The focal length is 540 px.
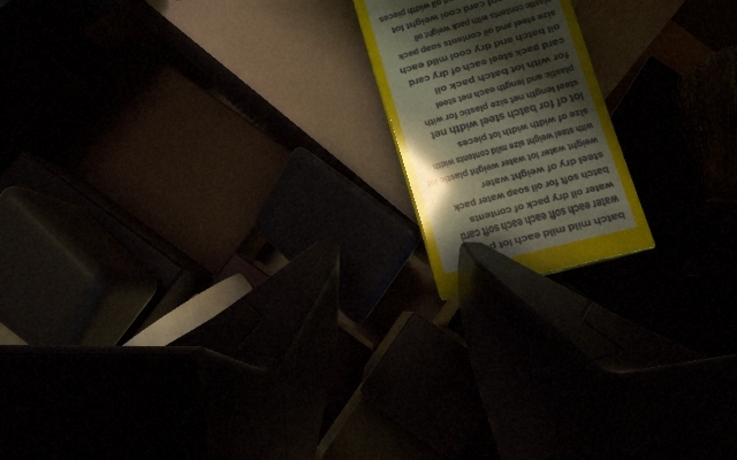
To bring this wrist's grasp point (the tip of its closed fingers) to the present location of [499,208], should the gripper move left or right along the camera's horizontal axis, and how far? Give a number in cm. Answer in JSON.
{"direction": "right", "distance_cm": 2.1}

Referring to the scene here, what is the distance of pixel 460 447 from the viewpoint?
119mm

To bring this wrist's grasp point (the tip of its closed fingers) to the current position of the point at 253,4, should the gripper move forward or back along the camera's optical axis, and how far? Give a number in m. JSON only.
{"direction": "forward", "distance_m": 0.034}

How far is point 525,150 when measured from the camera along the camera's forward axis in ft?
0.371

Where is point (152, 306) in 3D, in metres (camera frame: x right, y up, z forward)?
(-0.050, -0.018, 0.123)

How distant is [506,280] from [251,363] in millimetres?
45

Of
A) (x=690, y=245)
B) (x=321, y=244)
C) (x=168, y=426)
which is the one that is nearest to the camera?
(x=168, y=426)

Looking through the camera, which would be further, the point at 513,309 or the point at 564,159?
the point at 564,159

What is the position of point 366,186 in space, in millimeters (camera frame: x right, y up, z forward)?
(0, 11, 142)

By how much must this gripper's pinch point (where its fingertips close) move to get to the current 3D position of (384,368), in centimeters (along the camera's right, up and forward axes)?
(-0.3, -2.4, 0.9)

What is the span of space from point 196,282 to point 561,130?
0.095 metres

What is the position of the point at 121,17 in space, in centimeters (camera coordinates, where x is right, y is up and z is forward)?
(-8.4, 7.2, 18.3)

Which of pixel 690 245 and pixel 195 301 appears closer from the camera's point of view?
pixel 195 301

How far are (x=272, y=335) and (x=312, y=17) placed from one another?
0.107 metres

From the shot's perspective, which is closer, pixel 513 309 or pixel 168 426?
pixel 168 426

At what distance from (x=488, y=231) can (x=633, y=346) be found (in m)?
0.050

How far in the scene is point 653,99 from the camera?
15.9 centimetres

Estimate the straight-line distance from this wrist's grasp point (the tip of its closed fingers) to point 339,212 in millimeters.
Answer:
21

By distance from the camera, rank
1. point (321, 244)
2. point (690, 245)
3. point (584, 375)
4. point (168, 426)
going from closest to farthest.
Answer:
point (168, 426) → point (584, 375) → point (321, 244) → point (690, 245)

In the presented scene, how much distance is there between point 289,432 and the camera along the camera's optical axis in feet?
0.217

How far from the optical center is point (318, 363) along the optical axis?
8.3cm

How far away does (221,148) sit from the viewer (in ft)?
0.505

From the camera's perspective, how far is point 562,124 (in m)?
0.113

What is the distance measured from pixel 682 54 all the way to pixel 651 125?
52 mm

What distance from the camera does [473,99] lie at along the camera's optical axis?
11.5cm

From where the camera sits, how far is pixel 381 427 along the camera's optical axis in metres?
0.125

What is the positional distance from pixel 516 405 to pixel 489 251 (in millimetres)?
31
